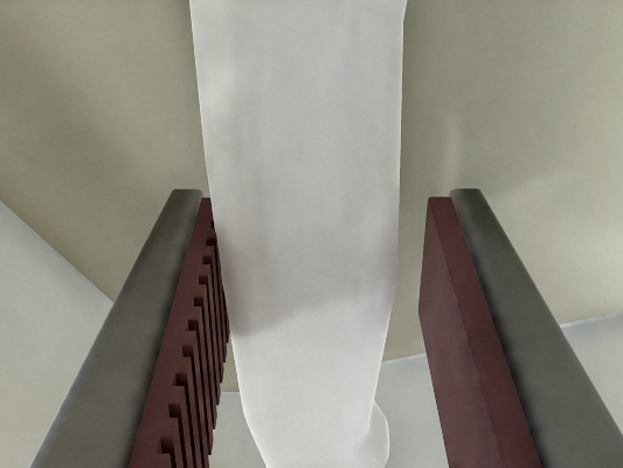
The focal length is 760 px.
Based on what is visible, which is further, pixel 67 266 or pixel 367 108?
pixel 67 266

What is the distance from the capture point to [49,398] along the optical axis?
134mm

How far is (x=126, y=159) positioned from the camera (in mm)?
121

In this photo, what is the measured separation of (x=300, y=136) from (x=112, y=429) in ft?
0.109

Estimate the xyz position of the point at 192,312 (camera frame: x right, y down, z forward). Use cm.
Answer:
(-1.2, 0.8, 7.8)

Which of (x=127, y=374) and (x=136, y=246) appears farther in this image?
(x=136, y=246)

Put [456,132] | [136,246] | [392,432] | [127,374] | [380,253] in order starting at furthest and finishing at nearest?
[392,432] → [136,246] → [456,132] → [380,253] → [127,374]

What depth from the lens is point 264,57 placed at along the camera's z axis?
0.230 ft

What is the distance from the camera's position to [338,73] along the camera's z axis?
71 mm

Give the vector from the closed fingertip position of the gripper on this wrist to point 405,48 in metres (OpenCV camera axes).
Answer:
(0.011, -0.029, 0.000)

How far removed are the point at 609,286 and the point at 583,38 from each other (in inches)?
2.42

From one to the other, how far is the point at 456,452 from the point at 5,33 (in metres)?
0.079

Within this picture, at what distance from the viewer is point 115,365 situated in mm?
70

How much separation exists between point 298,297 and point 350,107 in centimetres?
2.9

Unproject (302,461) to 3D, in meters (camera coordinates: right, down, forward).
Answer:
(-0.002, 0.039, 0.129)

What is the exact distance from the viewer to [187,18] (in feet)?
0.331

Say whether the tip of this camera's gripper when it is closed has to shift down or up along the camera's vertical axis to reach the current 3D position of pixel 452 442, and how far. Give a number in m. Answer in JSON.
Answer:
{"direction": "down", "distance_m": 0.019}

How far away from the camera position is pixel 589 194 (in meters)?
0.127

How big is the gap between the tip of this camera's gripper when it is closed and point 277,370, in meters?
0.017

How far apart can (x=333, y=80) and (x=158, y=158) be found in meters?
0.056

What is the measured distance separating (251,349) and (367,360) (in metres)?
0.016

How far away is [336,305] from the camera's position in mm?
95

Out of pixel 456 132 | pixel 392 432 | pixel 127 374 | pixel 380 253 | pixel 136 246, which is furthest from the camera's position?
pixel 392 432

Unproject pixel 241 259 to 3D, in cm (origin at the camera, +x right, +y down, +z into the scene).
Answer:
(-0.8, 0.3, 9.0)

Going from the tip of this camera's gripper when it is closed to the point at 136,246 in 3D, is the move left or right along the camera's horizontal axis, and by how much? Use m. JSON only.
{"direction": "left", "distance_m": 0.034}

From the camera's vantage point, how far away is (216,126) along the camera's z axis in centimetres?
7.7

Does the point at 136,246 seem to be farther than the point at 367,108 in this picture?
Yes
